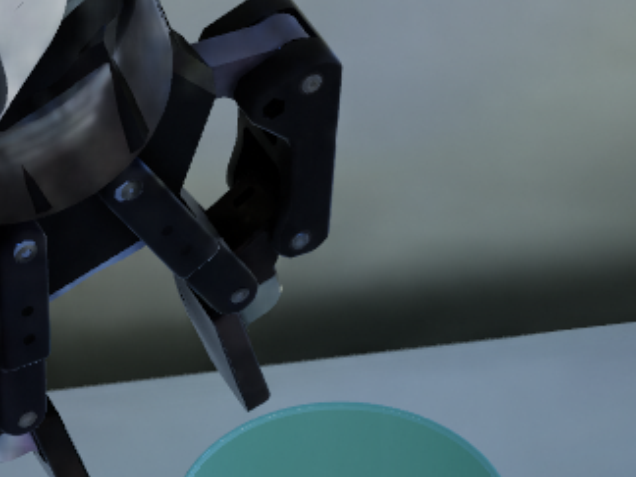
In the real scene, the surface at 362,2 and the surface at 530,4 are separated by 0.05 meters, point to point.
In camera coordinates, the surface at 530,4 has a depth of 1.26 meters.
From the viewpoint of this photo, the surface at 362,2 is 1.24 meters away.
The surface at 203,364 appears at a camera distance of 1.34 meters.
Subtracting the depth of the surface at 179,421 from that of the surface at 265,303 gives -0.29 meters.
